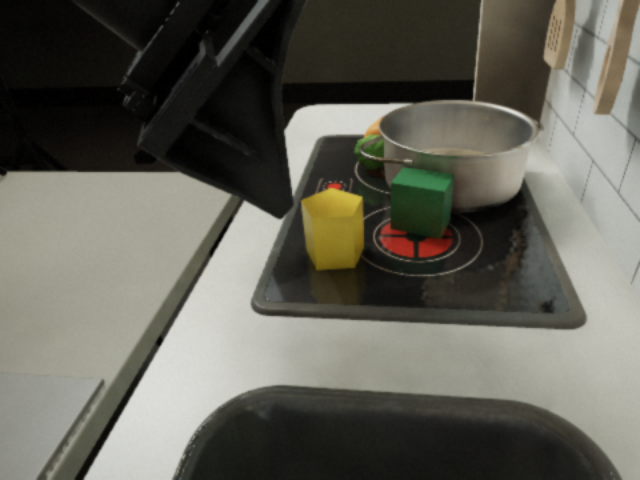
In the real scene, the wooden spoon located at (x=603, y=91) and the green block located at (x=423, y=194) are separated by 4.7 inches, point to point.
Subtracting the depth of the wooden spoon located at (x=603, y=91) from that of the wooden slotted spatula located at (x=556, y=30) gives 3.8 inches.
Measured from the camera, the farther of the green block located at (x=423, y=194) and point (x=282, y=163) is the green block located at (x=423, y=194).
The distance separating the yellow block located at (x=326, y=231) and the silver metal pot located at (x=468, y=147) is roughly 8.1 inches.
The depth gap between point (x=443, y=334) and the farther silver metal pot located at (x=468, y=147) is 6.6 inches.
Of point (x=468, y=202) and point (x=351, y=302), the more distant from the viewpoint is point (x=468, y=202).
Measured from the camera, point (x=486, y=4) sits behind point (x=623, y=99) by 4.9 inches.
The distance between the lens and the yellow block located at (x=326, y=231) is 11.4 inches.
